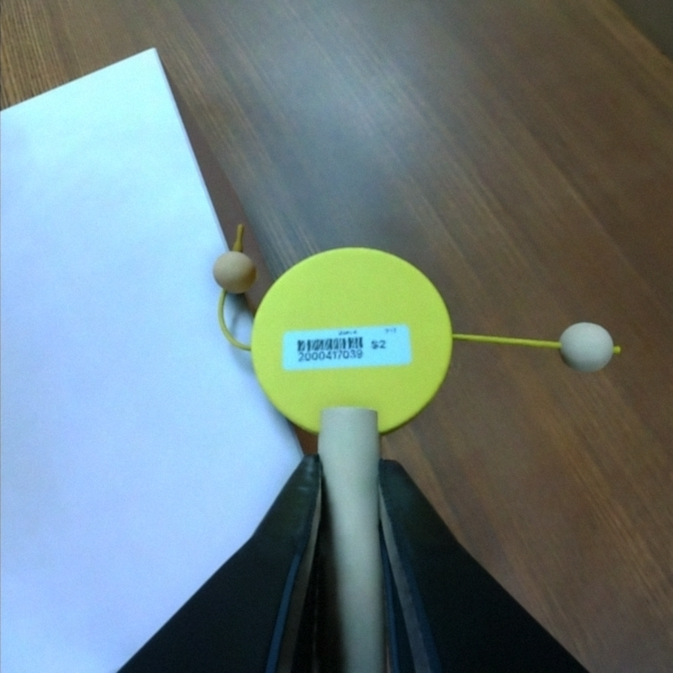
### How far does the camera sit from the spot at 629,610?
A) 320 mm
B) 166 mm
B)

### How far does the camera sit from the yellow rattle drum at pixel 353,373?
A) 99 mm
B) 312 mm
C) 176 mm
A)

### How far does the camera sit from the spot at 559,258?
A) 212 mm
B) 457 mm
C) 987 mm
A)

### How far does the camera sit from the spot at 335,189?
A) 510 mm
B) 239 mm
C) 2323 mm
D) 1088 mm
B)

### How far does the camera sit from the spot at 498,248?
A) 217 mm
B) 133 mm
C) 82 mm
A)

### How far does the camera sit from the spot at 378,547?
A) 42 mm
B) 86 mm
B)

